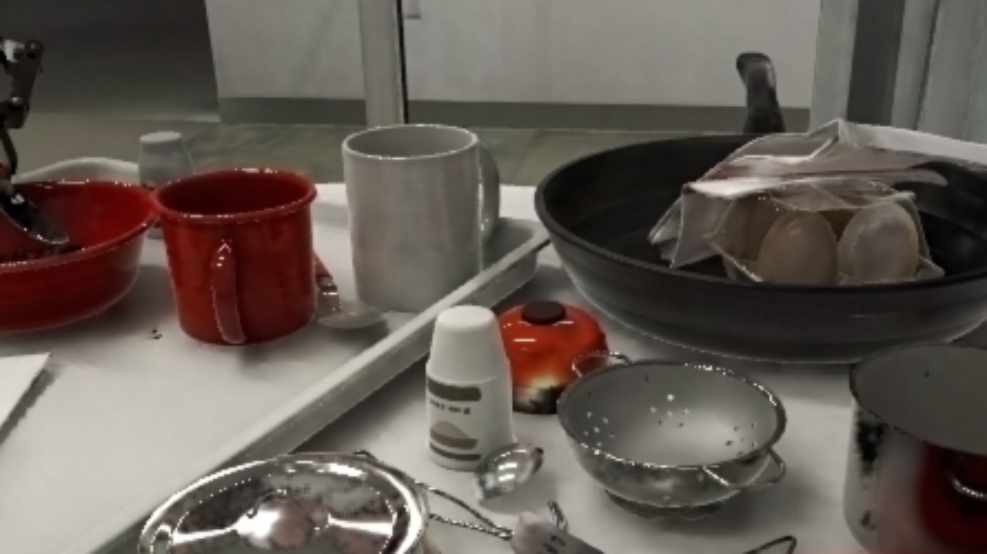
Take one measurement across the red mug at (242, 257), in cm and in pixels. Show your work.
True size ≈ 7.9 cm
Edges: (166, 257), (312, 257)
Apparent size = 312 - 166 = 146 px
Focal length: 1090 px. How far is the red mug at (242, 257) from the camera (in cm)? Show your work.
Distance = focal length · true size / apparent size = 1090 · 7.9 / 146 = 59.0 cm
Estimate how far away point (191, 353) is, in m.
0.608
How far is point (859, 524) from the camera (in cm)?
42.6
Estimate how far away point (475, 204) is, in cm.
65.4
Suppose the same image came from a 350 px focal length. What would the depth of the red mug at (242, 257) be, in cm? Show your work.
Distance = focal length · true size / apparent size = 350 · 7.9 / 146 = 18.9 cm
